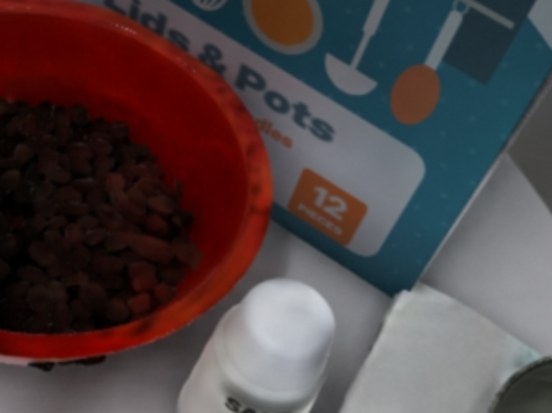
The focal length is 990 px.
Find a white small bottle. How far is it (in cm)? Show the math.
Position in the image: (245, 405)
Edge pixels: (205, 348), (313, 402)
Size in pixels = sqrt((313 - 205)^2 + (402 - 348)^2) = 121 px
Real size ≈ 4.0 cm
Depth = focal length * real size / size in pixels = 990 * 4.0 / 121 = 32.7 cm
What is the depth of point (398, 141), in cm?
35.6
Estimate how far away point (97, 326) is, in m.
0.354
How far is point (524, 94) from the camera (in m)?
0.316
